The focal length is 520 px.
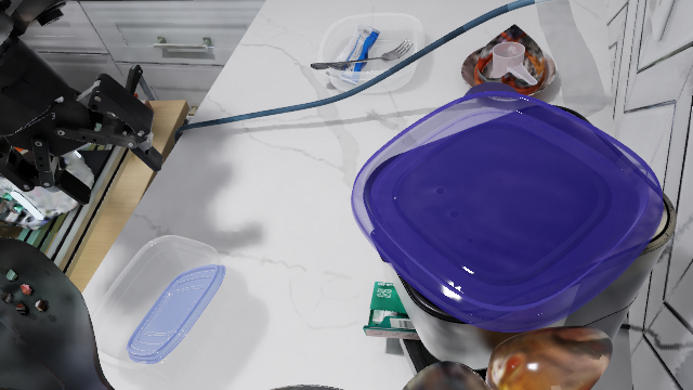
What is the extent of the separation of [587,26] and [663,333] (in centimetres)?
58.6

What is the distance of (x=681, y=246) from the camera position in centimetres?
39.9

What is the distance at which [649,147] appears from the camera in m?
0.52

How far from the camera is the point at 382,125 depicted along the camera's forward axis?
77.0cm

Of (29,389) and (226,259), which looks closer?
(29,389)

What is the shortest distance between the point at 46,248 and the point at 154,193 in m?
0.37

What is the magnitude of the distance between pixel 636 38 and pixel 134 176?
0.92 m

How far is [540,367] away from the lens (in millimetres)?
285

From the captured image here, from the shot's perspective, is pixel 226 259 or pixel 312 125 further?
pixel 312 125

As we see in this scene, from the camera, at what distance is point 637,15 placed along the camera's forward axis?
630mm

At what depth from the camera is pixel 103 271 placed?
2.226 ft

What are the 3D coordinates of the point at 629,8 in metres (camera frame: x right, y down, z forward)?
(0.371, -0.245, 0.678)

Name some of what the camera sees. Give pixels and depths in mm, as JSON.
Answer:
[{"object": "cord", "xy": [280, 109], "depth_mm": 756}, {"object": "measuring scoop", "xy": [513, 64], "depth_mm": 743}, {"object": "blue lid", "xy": [200, 281], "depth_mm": 559}, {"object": "purple lid", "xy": [513, 181], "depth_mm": 341}, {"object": "silver fork", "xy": [317, 66], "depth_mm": 793}]

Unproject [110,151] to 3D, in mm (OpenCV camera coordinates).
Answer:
(-487, -91, 1070)

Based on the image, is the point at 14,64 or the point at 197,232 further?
the point at 197,232

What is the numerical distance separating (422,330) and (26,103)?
354 millimetres

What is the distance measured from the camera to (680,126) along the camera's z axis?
43.0cm

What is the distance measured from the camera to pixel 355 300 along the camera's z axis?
59.2 cm
